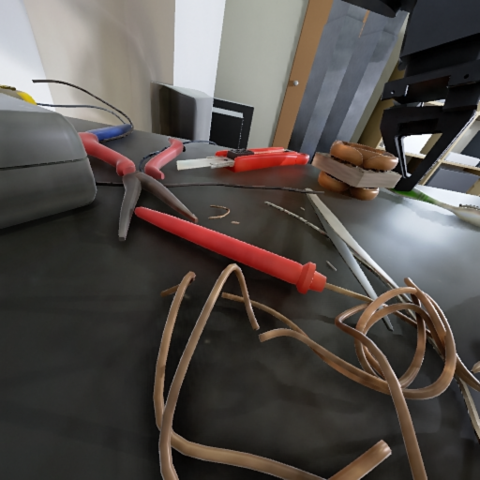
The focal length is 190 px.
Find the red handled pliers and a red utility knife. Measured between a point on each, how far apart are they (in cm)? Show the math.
Red handled pliers: at (119, 161), depth ≈ 12.6 cm
Red utility knife: at (265, 158), depth ≈ 21.2 cm
Offset in the image plane ≈ 11.6 cm
Depth offset = 21.2 - 12.6 = 8.6 cm
Straight-line distance = sqrt(offset in the image plane^2 + depth offset^2) = sqrt(11.6^2 + 8.6^2) = 14.4 cm
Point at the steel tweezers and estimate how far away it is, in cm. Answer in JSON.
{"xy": [341, 234], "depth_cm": 10.2}
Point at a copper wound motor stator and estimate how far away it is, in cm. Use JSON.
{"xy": [345, 164], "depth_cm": 18.2}
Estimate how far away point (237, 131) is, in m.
1.522
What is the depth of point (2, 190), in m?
0.071
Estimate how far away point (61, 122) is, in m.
0.080
